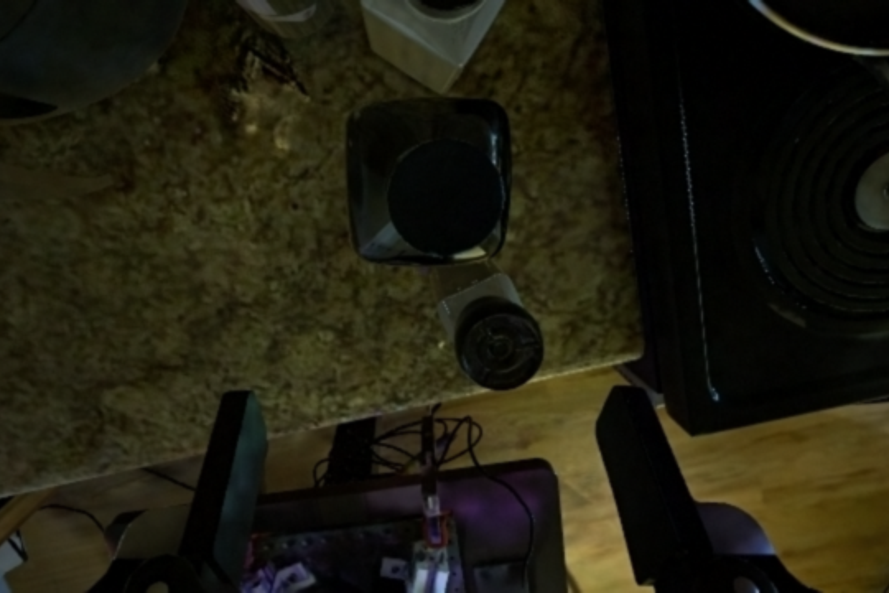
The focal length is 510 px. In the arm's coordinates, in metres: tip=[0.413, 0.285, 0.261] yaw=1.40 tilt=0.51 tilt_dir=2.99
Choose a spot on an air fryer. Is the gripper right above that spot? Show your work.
Air fryer: at (5, 86)
Where the gripper would land: (408, 224)
Error right in the picture ≈ -0.238 m
Error up in the picture ≈ 0.095 m
Picture right, in the arm's axes = (cos(yaw), sin(yaw)) = (cos(1.40), sin(1.40)) = (0.170, 0.985)
Picture up, in the arm's axes = (-sin(yaw), cos(yaw)) = (-0.985, 0.170)
Move = error right × picture right + error up × picture up = -0.238 × (0.170, 0.985) + 0.095 × (-0.985, 0.170) = (-0.134, -0.218) m
Target = tip + move = (0.413, 0.285) + (-0.134, -0.218) = (0.279, 0.067) m
Distance to move = √((-0.134)² + (-0.218)²) = 0.256 m
Lined up (within 0.02 m)? 0.256 ≥ 0.02, so no
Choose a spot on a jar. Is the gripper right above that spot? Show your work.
Jar: at (448, 51)
Where the gripper would land: (408, 224)
Error right in the picture ≈ 0.020 m
Error up in the picture ≈ 0.114 m
Picture right, in the arm's axes = (cos(yaw), sin(yaw)) = (cos(1.40), sin(1.40)) = (0.170, 0.985)
Picture up, in the arm's axes = (-sin(yaw), cos(yaw)) = (-0.985, 0.170)
Move = error right × picture right + error up × picture up = 0.020 × (0.170, 0.985) + 0.114 × (-0.985, 0.170) = (-0.109, 0.039) m
Target = tip + move = (0.413, 0.285) + (-0.109, 0.039) = (0.304, 0.324) m
Distance to move = √((-0.109)² + 0.039²) = 0.116 m
Lined up (within 0.02 m)? 0.116 ≥ 0.02, so no
